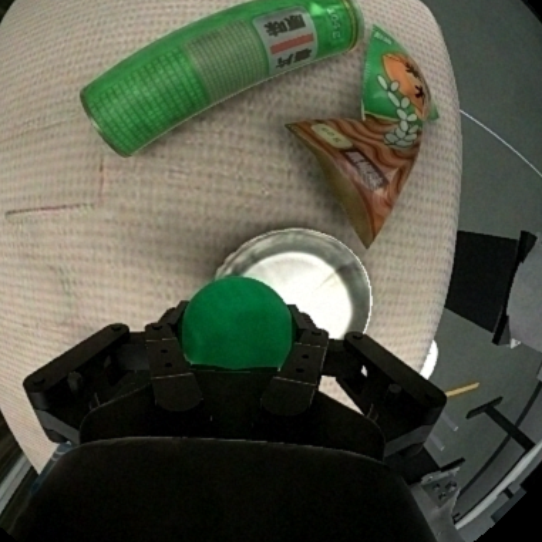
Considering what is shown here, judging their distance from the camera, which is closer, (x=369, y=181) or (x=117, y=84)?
(x=117, y=84)

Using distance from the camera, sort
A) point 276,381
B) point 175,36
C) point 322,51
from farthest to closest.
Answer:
1. point 322,51
2. point 175,36
3. point 276,381

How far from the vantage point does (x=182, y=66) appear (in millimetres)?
106

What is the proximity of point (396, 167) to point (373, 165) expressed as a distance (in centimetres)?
1.7

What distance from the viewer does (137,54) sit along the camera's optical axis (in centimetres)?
9.9

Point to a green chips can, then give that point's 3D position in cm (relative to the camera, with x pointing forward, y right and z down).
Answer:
(154, 96), at (11.2, -6.5, -10.0)

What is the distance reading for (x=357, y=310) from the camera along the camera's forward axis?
0.22m

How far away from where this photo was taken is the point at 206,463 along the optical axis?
2.3cm

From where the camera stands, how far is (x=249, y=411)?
64mm

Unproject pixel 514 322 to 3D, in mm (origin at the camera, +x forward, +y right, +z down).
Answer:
(257, 362, 86)

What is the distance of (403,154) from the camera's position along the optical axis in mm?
147

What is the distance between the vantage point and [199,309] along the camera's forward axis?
0.12 meters

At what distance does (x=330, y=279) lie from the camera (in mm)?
214

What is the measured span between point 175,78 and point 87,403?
0.16 m

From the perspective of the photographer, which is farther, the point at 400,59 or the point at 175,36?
the point at 400,59

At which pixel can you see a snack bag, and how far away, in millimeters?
(394, 120), 149 millimeters

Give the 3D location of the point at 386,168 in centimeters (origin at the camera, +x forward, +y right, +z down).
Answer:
(15.0, 7.8, -6.6)

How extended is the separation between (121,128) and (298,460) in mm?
167

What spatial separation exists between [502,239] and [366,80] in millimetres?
323
